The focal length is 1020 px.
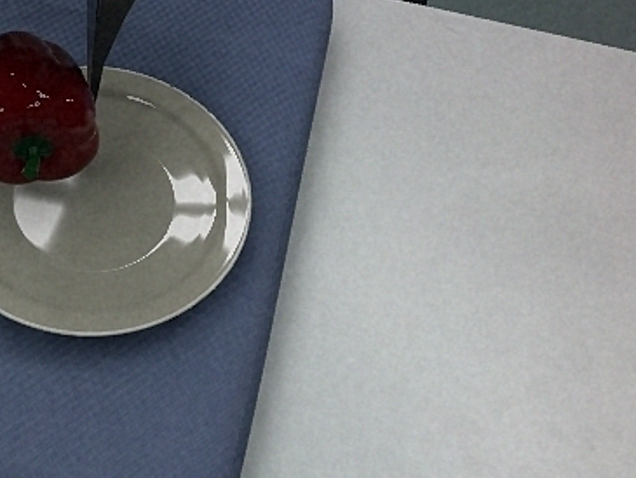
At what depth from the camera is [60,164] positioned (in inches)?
22.37

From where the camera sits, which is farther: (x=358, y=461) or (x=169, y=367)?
(x=358, y=461)

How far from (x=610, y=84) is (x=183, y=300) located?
41.3 centimetres

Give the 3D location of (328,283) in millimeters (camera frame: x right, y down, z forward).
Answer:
(7, 29, 679)

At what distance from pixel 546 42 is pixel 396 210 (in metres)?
0.21

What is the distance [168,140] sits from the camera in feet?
2.12

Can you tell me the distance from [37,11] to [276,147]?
19.3cm

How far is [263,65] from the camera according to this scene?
0.71m

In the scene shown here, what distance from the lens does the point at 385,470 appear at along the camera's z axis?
0.62 meters

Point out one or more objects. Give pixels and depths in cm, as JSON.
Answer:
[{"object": "red pepper", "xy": [47, 135], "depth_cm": 55.0}]

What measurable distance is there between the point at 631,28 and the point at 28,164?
1600 mm

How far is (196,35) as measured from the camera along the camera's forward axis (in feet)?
2.33

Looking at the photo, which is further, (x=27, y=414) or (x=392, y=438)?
(x=392, y=438)

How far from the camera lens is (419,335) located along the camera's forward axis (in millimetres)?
672

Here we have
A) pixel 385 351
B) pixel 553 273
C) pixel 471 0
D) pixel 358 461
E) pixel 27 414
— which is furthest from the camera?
pixel 471 0

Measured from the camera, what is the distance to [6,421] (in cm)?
54.0

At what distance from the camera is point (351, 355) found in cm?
65.5

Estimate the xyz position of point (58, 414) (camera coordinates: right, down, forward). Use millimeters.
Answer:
(-143, 97, 548)
